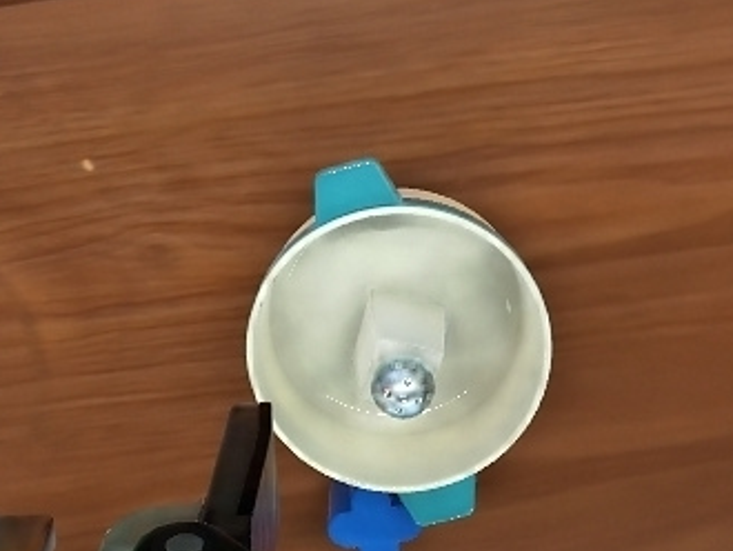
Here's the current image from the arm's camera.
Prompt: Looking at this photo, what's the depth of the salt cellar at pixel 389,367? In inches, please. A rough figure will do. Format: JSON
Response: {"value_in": 16}

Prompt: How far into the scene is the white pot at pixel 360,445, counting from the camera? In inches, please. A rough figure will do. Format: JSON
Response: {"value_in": 18}

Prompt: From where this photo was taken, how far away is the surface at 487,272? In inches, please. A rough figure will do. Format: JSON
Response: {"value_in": 18}

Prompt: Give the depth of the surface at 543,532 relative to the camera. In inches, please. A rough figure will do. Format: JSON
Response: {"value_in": 20}

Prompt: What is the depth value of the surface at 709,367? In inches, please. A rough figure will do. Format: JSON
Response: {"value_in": 19}

